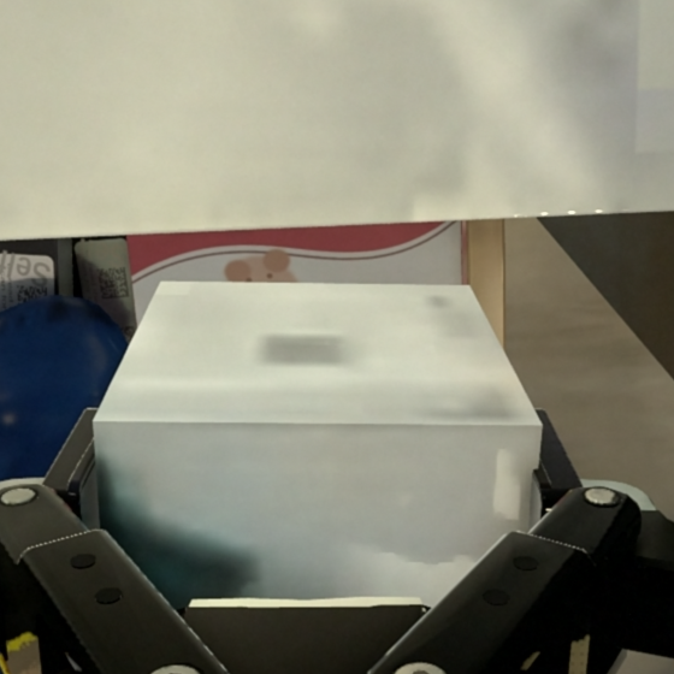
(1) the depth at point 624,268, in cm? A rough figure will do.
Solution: The z-distance from the camera to point 624,268 is 47 centimetres.
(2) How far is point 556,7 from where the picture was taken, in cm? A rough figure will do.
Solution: Point 556,7 appears at a camera distance of 26 centimetres.
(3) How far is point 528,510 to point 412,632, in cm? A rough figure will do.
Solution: The distance of point 528,510 from point 412,632 is about 6 centimetres.
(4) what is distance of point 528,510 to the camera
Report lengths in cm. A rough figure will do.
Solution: From where the picture was taken, point 528,510 is about 17 centimetres away.
